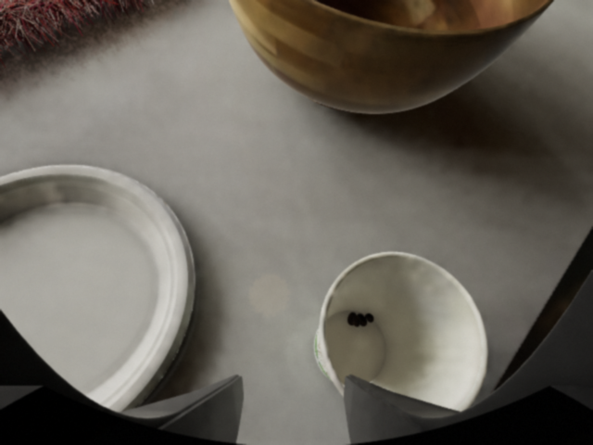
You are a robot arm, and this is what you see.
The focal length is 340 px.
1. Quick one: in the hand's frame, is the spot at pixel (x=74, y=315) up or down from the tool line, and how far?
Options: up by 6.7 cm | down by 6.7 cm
down by 6.7 cm
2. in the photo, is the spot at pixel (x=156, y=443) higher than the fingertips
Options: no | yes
no
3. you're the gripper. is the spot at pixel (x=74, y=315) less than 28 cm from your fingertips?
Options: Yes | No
Yes
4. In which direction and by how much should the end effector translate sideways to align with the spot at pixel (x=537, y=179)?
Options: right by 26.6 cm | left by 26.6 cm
right by 26.6 cm
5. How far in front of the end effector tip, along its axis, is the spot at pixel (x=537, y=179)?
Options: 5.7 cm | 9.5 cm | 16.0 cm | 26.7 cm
26.7 cm
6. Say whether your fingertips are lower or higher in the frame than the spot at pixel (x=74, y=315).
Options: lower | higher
lower
